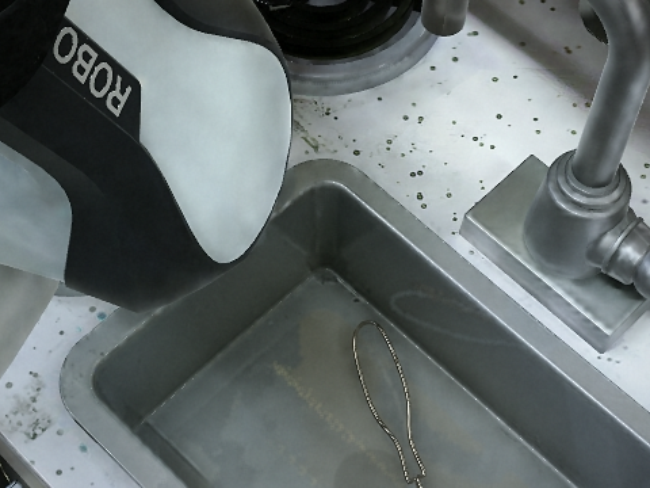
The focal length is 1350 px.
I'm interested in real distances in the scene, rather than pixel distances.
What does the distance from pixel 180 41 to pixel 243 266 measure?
336 mm

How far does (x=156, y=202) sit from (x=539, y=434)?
0.369m

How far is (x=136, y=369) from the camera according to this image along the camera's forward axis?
2.112 ft

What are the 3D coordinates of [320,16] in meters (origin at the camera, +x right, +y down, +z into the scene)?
(-0.002, -0.119, 0.704)

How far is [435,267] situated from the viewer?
0.644m

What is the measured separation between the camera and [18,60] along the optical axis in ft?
0.863

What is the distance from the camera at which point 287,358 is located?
694mm

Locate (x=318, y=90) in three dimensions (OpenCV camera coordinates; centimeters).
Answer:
(-0.3, -7.9, 69.3)

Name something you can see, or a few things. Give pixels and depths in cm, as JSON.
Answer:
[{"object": "tap spout", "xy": [612, 99], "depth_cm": 52.9}]

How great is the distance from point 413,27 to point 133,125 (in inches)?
16.01

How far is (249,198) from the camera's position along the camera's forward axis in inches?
14.65

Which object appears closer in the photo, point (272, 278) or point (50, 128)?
point (50, 128)

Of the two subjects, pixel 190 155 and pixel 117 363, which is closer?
pixel 190 155

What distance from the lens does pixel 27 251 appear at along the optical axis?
36.7 centimetres

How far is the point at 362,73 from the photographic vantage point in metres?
0.691

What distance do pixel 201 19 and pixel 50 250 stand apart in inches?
3.00

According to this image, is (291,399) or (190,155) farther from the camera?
(291,399)

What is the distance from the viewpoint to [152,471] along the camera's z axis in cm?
59.0
